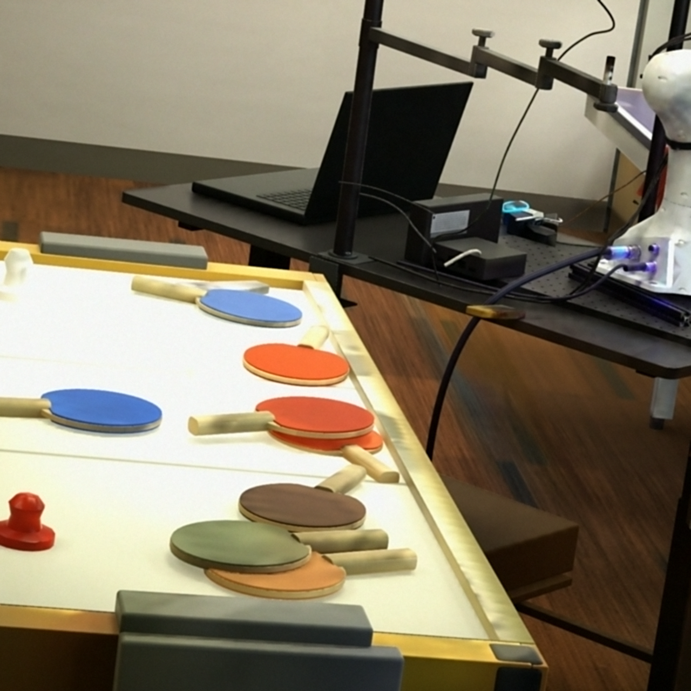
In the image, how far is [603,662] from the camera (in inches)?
199.65

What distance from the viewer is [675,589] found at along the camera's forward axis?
4601 millimetres

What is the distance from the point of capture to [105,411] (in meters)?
3.52

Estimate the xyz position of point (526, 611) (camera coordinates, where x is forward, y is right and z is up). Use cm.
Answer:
(483.2, 31.4, -46.2)

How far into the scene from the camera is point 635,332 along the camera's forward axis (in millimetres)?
4416

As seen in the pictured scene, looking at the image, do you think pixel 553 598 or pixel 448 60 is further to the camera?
pixel 553 598

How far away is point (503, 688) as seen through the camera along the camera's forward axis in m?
2.87

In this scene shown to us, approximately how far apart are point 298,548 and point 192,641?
12.81 inches

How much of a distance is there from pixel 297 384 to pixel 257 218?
110.4cm

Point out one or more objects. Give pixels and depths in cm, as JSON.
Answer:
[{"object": "blue table tennis bat", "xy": [261, 305], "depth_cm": 414.9}, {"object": "red table tennis bat", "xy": [307, 362], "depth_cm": 387.7}]

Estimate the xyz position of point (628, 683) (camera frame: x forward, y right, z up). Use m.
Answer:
(4.985, 0.505, -0.605)

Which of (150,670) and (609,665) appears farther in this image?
(609,665)

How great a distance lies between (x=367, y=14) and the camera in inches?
178.93

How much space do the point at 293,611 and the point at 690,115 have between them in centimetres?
179.4

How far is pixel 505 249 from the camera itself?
182.96 inches

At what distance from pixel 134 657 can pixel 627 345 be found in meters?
1.72

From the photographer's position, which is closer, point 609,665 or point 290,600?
point 290,600

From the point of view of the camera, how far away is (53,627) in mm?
2791
